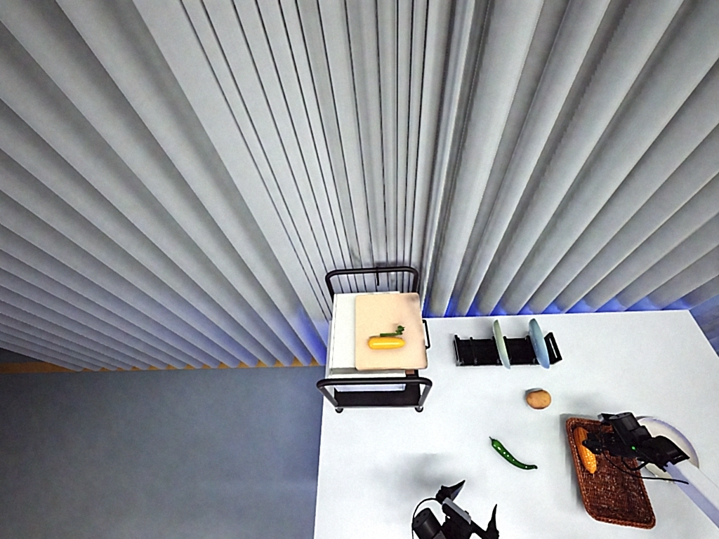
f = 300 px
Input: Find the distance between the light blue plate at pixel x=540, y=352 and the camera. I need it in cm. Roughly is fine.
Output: 110 cm.
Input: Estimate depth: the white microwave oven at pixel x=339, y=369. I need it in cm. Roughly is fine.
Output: 98 cm.
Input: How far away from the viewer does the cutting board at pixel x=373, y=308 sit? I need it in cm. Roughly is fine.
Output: 107 cm.
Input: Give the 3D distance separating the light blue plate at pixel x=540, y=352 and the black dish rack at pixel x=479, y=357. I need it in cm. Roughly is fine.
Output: 23 cm.
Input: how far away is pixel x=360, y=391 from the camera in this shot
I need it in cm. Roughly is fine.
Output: 114 cm.
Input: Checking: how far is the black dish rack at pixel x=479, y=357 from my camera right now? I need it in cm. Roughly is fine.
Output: 126 cm.
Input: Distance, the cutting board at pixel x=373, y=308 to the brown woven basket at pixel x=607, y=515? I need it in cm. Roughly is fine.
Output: 96 cm.
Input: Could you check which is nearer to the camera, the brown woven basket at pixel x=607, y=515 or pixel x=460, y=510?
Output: Pixel x=460, y=510.
